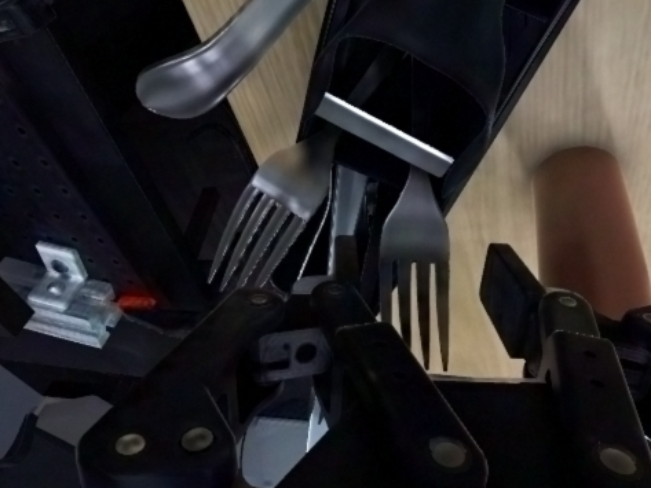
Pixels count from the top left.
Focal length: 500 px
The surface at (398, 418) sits 78 mm from the camera.
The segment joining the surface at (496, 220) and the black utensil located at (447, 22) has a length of 223 mm.
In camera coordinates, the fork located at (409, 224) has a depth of 180 mm.
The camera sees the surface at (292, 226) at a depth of 173 mm.
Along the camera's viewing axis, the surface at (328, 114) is 165 mm out.
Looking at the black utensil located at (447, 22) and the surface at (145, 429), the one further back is the black utensil located at (447, 22).
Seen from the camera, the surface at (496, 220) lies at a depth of 330 mm.
